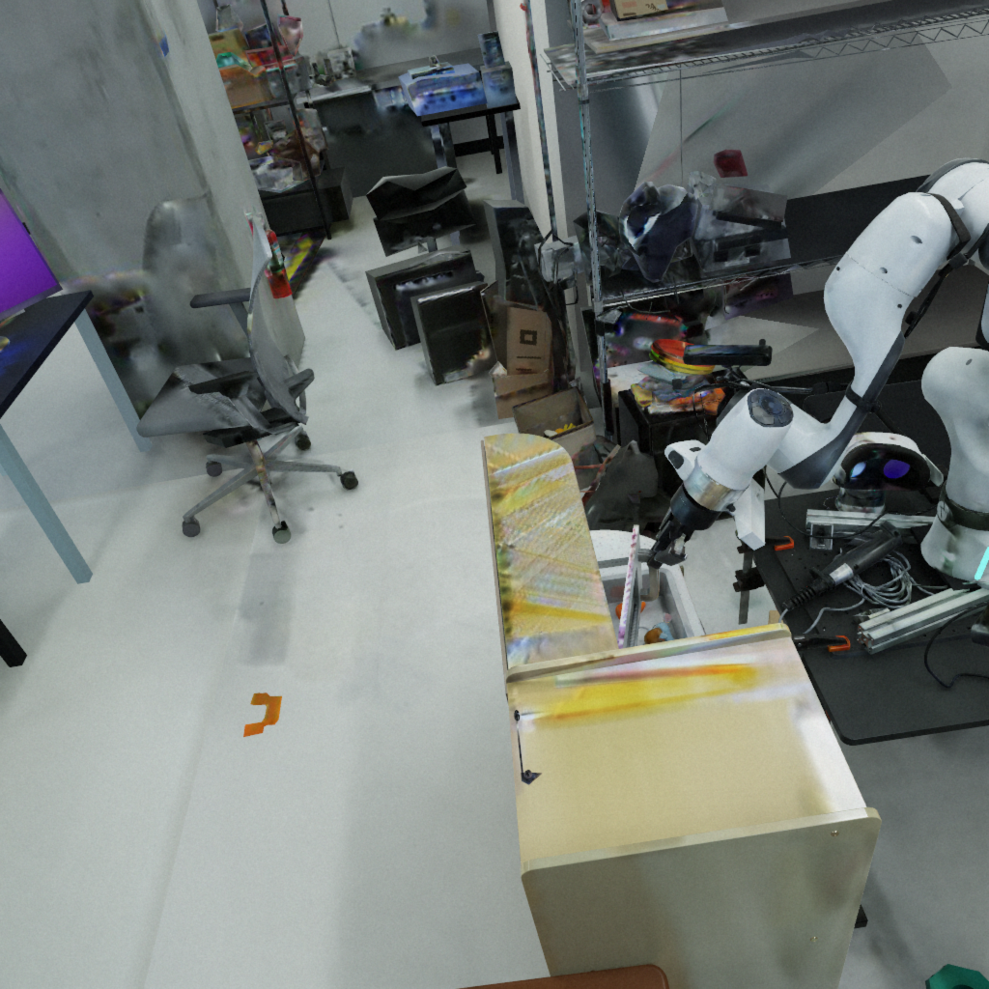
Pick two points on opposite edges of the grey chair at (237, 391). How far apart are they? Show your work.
Physical size ≈ 62.0 cm
Endpoints: (136, 429), (297, 369)
Size in the image = √((297 − 136)² + (429 − 369)²) = 172 px
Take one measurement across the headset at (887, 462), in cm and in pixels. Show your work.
Physical size ≈ 11.4 cm
Endpoints: (887, 490), (889, 432)
Size in the image = √((889 − 887)² + (490 − 432)²) = 58 px
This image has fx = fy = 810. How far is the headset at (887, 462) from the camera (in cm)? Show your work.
Distance from the camera = focal length × physical size / size in the image = 810 × 11.4 / 58 = 159.2 cm
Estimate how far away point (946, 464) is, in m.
2.115
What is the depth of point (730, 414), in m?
1.144
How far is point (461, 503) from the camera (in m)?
3.074
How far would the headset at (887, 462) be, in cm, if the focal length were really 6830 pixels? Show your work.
Distance from the camera = focal length × physical size / size in the image = 6830 × 11.4 / 58 = 1342.4 cm
